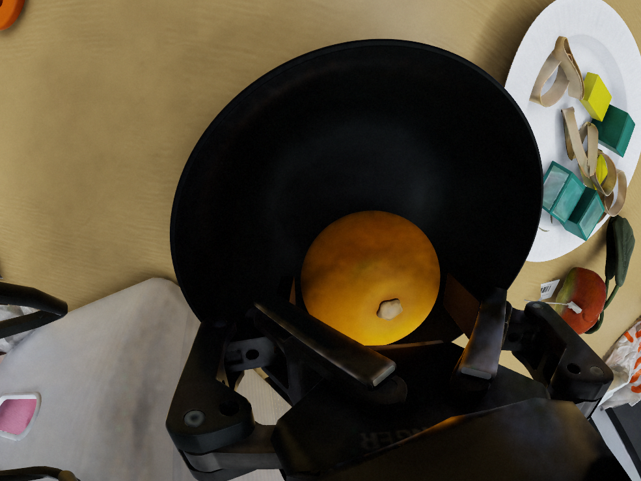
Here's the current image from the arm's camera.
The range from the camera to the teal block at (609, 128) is 14.5cm.
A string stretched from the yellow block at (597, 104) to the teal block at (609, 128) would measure 2.5cm.
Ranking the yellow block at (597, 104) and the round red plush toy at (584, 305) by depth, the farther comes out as the round red plush toy.
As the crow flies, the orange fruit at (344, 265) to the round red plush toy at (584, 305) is 28.7cm.
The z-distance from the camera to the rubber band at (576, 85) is 12.7cm.
